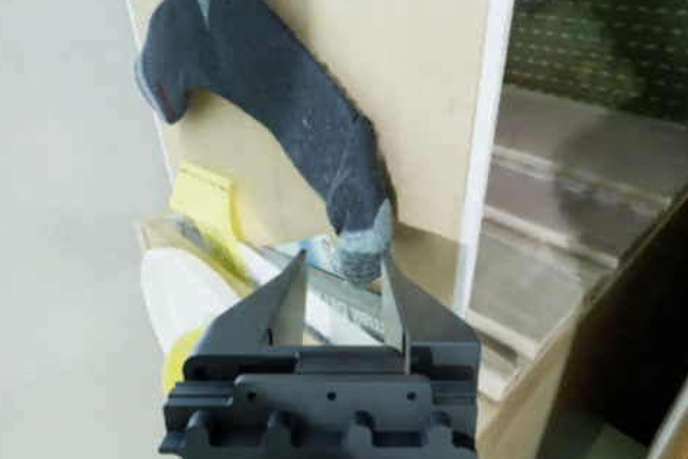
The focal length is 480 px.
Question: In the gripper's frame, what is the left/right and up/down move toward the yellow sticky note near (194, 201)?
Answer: left 136mm; down 26mm

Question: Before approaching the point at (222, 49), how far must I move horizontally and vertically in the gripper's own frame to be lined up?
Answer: left 76mm; up 93mm

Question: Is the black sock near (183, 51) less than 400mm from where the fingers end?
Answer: yes

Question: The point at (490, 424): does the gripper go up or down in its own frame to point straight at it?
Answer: down

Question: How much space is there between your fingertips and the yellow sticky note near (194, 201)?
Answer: approximately 245mm

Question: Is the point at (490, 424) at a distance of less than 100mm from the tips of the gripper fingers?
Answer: no

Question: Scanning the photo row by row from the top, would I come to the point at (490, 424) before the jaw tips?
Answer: no

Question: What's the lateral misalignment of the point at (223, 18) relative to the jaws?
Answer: left 70mm

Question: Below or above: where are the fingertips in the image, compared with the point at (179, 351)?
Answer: above

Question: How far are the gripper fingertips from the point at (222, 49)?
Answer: approximately 163mm

